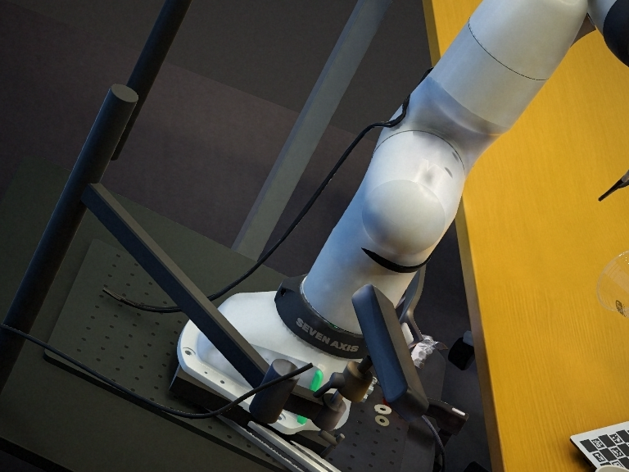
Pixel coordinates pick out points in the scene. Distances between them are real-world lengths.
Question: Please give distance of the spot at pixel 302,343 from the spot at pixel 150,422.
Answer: roughly 0.20 metres

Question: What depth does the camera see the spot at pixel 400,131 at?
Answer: roughly 2.86 metres

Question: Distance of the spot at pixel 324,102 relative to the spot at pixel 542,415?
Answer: roughly 1.84 metres

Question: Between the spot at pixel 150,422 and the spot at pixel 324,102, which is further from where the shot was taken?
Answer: the spot at pixel 324,102

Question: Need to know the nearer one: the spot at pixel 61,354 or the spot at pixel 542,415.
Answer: the spot at pixel 61,354

